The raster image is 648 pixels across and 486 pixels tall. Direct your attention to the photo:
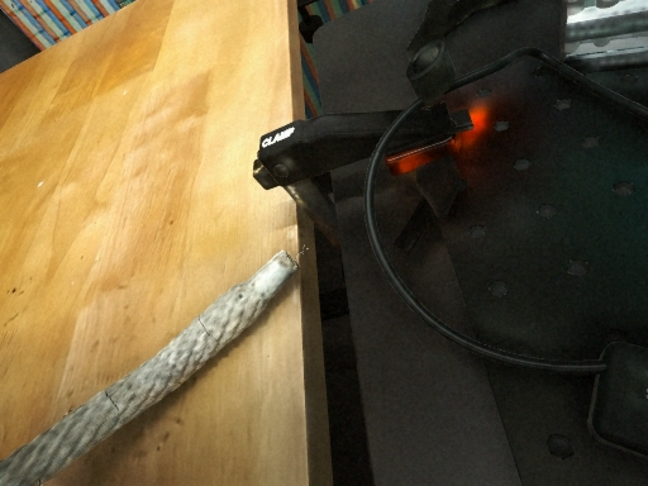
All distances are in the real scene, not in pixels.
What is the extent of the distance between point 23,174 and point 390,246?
39.3 cm

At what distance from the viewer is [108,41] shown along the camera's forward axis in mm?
526

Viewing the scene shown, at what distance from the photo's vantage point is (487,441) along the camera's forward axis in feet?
0.429

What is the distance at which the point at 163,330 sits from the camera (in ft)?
0.729

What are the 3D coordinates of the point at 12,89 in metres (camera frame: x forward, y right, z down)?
(0.574, -0.425, -0.209)

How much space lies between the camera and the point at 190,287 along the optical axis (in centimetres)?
23.2

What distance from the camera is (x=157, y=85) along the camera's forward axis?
1.299 ft

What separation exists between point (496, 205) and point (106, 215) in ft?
0.873

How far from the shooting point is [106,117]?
0.402 m

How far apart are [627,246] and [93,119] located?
442mm

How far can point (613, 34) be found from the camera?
166 millimetres

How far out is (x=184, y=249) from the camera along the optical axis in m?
0.252

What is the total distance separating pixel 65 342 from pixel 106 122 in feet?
0.761

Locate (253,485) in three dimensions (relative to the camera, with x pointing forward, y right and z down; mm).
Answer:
(161, -27, 92)

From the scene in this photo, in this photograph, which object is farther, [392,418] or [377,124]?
[377,124]

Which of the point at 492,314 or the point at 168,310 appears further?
the point at 168,310
